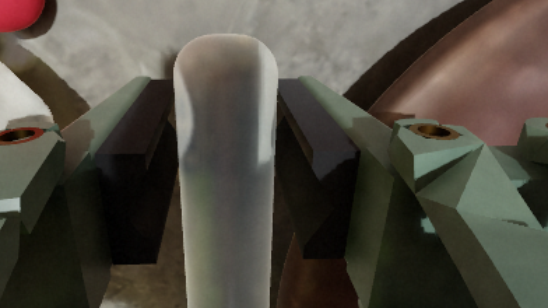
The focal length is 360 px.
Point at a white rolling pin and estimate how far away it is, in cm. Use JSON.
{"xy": [215, 163], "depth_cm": 8.7}
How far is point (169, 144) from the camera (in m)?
0.095
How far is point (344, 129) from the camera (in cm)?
6.4
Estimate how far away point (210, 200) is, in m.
0.091
